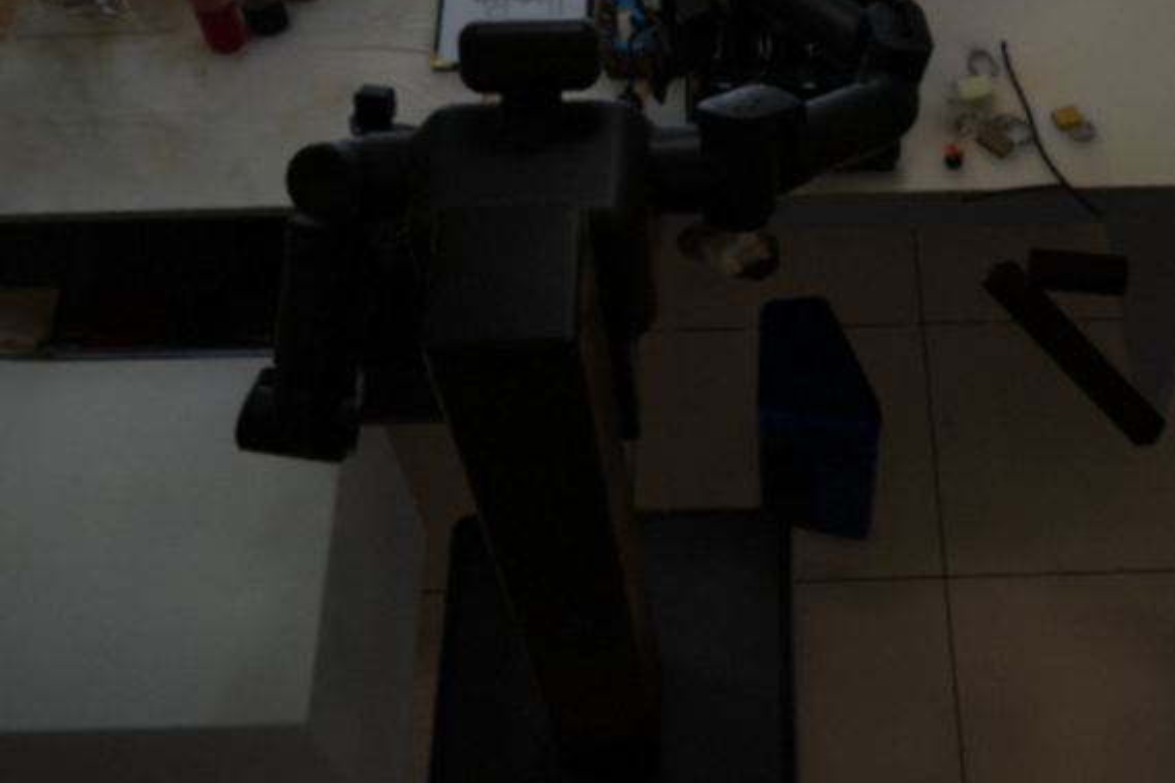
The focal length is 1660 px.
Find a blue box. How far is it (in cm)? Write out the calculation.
Pixel: (810, 476)
Endpoints: (758, 419), (881, 419)
Apparent size = 881 - 758 = 123 px
Actual size ≈ 20.2 cm
Depth = focal length · actual size / apparent size = 1660 · 20.2 / 123 = 272.6 cm
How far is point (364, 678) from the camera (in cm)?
251.0
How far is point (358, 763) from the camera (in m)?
2.458
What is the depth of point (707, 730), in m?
2.587
